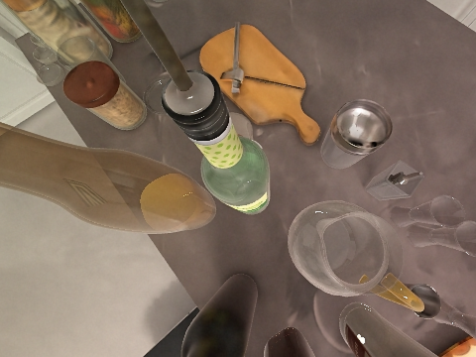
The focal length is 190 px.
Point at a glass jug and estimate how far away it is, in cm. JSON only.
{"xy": [356, 261], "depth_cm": 33.5}
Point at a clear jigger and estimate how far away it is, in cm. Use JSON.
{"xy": [448, 210], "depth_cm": 29.1}
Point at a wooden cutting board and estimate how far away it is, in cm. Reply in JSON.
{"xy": [286, 99], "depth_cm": 43.4}
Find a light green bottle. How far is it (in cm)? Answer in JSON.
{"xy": [244, 162], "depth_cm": 17.0}
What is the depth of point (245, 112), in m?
0.43
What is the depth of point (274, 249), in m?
0.37
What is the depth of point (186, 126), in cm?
9.5
